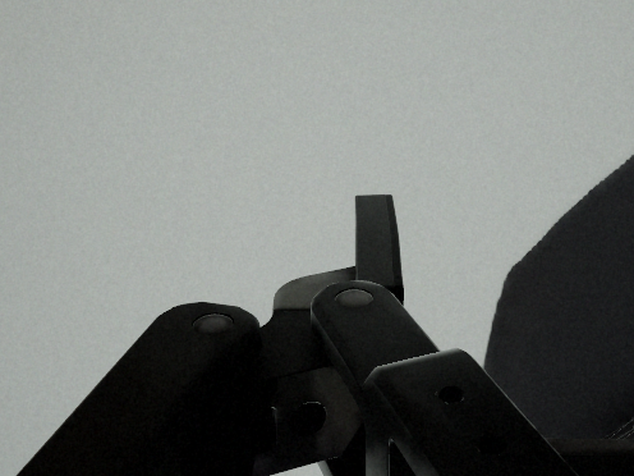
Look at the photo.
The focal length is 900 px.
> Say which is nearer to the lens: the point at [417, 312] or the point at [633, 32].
The point at [633, 32].
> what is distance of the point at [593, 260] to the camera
Roughly 12.2 inches.
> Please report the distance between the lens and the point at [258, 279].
Roughly 13.6 inches.
